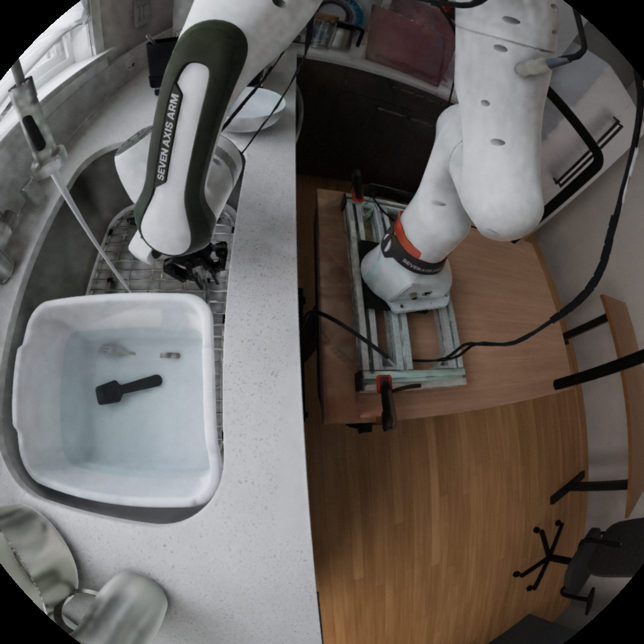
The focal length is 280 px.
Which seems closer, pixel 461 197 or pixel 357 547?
pixel 461 197

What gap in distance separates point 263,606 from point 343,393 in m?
0.404

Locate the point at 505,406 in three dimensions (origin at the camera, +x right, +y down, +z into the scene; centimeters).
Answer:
(120.6, 55.5, 148.3)

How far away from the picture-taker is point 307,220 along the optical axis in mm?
1601

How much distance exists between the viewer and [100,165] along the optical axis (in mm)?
436

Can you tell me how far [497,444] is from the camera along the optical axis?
4.501 ft

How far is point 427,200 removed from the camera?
37.7 cm

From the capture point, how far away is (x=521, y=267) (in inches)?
32.05

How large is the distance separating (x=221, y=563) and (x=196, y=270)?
1.882 ft

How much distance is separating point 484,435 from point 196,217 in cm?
176.4

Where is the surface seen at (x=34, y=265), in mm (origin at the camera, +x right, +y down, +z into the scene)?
(-530, -104, 306)

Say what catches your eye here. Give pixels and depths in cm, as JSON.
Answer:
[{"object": "tap spout", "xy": [56, 159], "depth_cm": 17.5}, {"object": "metal pitcher", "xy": [146, 582], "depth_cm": 18.1}, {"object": "white plastic dish tub", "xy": [126, 414], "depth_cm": 38.3}]

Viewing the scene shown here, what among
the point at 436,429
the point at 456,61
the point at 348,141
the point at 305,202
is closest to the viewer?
the point at 456,61

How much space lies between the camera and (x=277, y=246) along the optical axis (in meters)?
0.407

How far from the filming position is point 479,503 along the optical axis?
1.209 meters

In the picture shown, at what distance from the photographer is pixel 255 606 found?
0.214 meters

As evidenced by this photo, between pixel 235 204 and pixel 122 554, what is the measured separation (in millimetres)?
760

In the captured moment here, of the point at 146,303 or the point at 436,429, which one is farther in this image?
the point at 436,429
